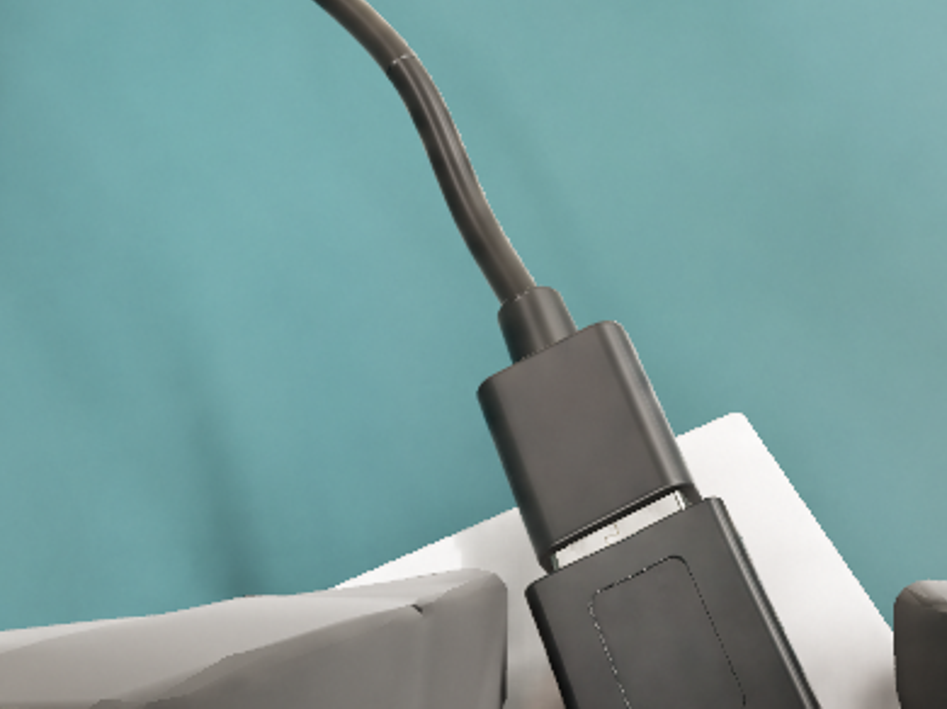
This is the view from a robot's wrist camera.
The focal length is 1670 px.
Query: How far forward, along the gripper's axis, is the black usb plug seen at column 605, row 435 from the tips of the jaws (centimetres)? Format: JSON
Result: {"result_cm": 1.2}
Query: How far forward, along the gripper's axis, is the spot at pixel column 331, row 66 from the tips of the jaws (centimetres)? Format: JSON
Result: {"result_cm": 12.3}
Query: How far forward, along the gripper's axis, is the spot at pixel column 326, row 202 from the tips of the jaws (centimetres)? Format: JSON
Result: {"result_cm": 10.0}
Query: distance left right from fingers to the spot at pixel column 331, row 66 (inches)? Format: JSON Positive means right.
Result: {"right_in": -2.1}
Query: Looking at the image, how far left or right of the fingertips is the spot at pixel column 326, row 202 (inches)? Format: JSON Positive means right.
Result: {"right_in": -1.9}
